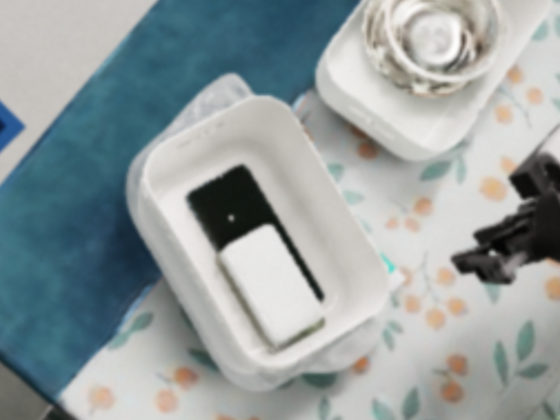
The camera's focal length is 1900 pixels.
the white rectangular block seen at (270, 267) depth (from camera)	1.86 meters
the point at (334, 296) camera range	1.90 meters
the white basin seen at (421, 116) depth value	1.99 meters
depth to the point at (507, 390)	1.94 meters
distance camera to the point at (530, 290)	1.97 meters
